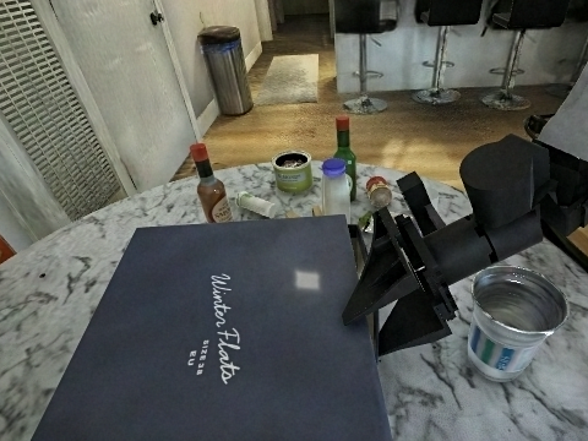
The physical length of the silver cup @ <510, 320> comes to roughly 136 millimetres.
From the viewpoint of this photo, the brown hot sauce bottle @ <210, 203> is 640 millimetres away.
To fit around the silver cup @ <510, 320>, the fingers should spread 94 millimetres.
